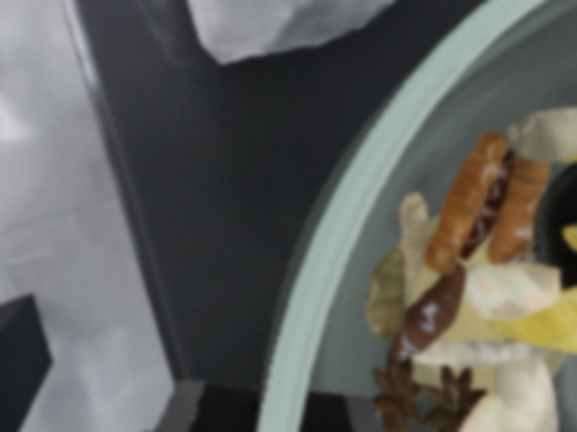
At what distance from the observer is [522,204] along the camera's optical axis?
0.157 metres

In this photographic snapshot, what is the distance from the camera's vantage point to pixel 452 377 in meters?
0.171

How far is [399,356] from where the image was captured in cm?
16.5

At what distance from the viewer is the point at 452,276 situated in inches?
6.43

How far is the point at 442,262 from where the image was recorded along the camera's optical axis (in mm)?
157

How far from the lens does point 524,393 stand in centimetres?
17.3

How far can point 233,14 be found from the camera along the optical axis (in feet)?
0.386

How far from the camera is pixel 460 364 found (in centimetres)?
17.1

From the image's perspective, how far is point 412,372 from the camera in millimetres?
166

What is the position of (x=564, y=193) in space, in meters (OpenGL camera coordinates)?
(0.096, 0.012, -0.167)
